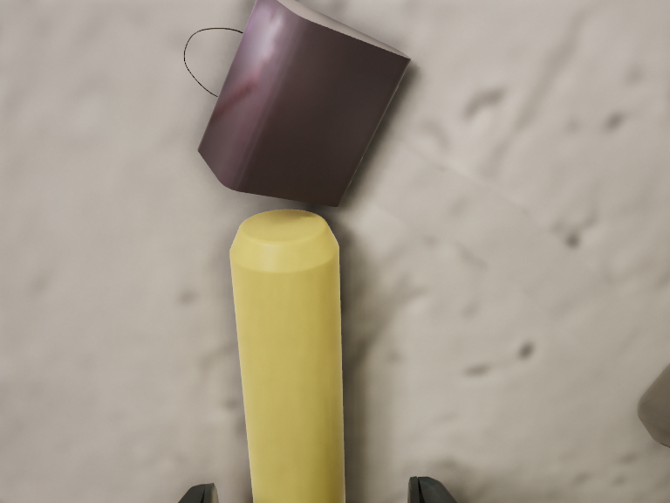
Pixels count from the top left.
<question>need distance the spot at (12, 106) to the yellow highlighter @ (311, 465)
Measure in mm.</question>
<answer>They're about 56 mm apart.</answer>
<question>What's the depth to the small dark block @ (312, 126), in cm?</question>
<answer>Depth: 7.7 cm.</answer>
